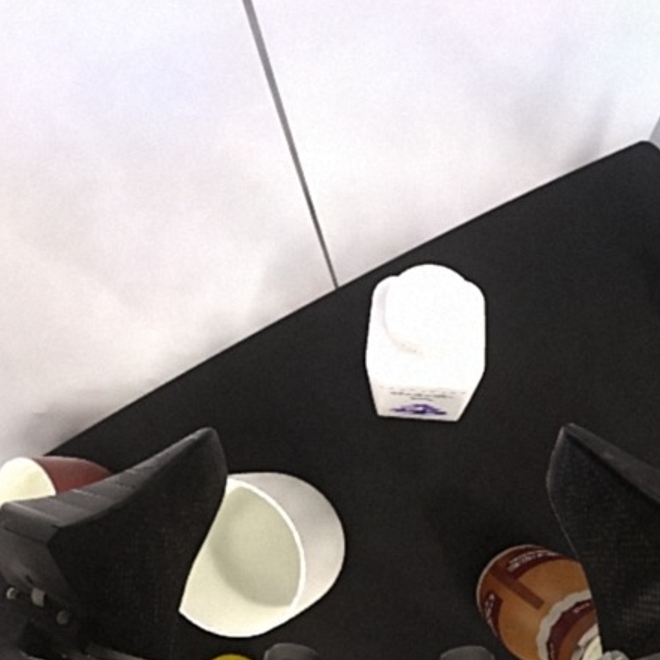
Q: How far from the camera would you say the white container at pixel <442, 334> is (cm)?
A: 16.3
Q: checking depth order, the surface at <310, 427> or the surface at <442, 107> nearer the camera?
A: surface at <442, 107>
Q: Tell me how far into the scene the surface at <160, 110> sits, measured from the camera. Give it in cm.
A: 14.0
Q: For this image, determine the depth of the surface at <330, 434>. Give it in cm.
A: 28.1
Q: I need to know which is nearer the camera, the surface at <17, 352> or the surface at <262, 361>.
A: surface at <17, 352>
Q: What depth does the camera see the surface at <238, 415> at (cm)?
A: 29.7
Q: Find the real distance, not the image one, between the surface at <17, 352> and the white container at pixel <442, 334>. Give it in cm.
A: 23.9
